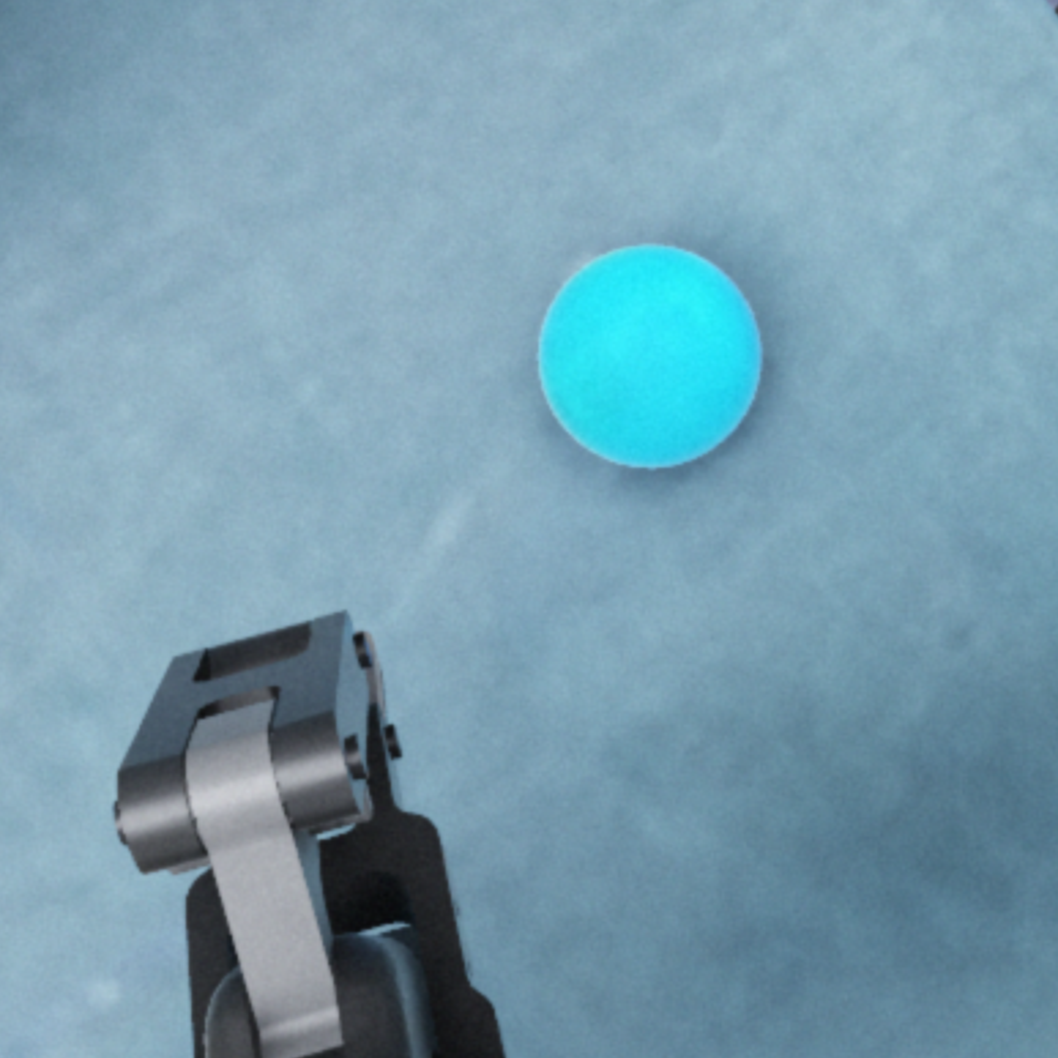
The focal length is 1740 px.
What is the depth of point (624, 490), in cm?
41.9
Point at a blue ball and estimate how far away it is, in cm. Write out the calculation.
Location: (608, 345)
Edge pixels: (538, 356), (760, 356)
Size in pixels = 760 - 538 = 222 px
Real size ≈ 4.9 cm
Distance = focal length * real size / size in pixels = 1740 * 4.9 / 222 = 38.4 cm
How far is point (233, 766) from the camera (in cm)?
18.6
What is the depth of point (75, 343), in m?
0.421
